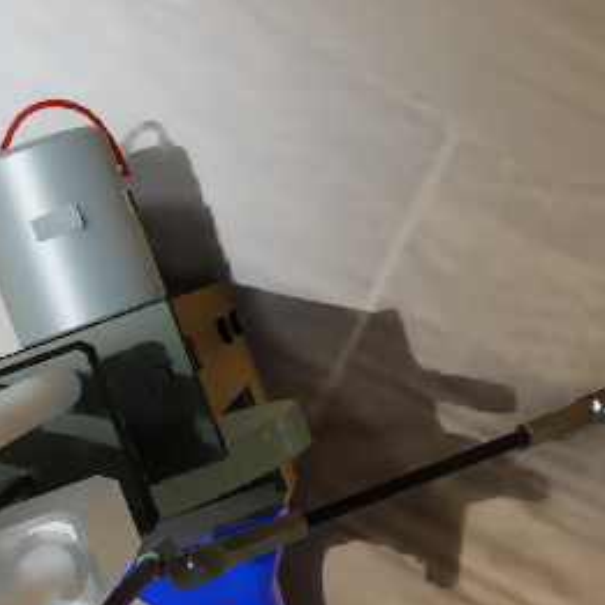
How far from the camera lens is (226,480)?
12.97 inches

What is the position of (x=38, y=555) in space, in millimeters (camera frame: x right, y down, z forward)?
(-39, 37, 230)

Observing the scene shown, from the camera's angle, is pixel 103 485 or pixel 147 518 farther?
pixel 147 518

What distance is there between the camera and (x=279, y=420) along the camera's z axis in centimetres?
34.6

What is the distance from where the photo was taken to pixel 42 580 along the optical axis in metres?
0.220

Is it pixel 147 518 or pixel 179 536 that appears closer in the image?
pixel 147 518

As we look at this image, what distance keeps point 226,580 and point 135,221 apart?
3.80 inches

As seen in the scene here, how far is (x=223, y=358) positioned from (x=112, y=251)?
0.125ft

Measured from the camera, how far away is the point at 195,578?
1.174 ft

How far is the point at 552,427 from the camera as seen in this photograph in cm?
42.7

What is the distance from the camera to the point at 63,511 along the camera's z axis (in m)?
0.240

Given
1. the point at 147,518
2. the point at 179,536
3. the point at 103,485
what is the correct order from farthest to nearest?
1. the point at 179,536
2. the point at 147,518
3. the point at 103,485

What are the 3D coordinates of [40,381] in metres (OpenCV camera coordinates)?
(-0.044, 0.013, 0.264)

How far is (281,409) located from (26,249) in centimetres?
7.9

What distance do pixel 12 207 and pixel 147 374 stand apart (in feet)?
0.297

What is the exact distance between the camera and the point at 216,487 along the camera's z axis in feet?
1.079

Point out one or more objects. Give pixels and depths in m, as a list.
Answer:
- tufting gun (172,460): 0.316 m

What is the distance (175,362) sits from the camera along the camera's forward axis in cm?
31.5
